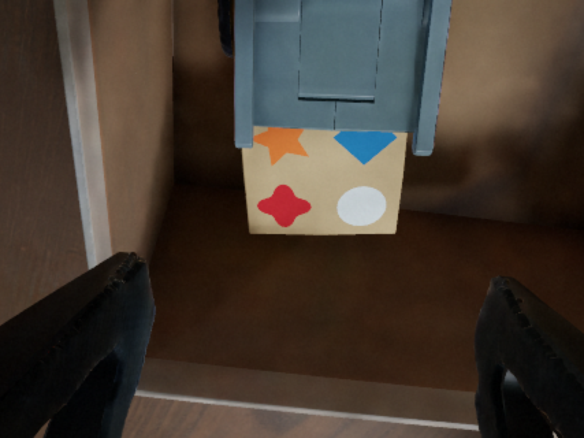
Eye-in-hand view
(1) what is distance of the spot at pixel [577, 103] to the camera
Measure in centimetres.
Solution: About 22.1 cm
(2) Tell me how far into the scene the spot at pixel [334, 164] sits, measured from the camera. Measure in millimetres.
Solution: About 181 mm
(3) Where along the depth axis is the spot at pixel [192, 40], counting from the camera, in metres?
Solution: About 0.210 m
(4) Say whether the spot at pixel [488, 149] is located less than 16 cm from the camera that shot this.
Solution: No
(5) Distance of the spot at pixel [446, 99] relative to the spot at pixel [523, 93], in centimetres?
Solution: About 2.7 cm
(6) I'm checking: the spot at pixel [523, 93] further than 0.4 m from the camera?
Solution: No
